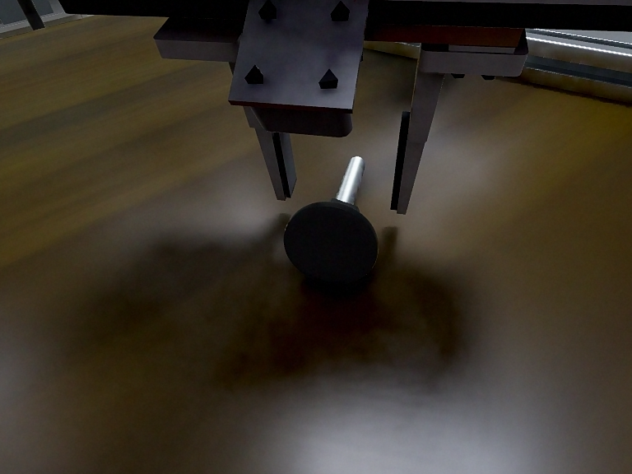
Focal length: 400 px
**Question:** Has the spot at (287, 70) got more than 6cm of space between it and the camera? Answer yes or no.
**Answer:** Yes

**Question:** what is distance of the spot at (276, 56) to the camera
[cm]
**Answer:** 8.7cm

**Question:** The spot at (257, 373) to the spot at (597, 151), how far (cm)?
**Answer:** 22.7cm

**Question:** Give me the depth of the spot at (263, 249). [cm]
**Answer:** 19.2cm

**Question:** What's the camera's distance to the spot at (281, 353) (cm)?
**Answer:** 15.5cm

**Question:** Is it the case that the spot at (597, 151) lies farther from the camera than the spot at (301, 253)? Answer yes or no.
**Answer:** Yes

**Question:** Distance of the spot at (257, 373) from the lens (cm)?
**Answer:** 15.0cm

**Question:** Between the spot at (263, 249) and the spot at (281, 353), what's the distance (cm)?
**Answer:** 5.5cm

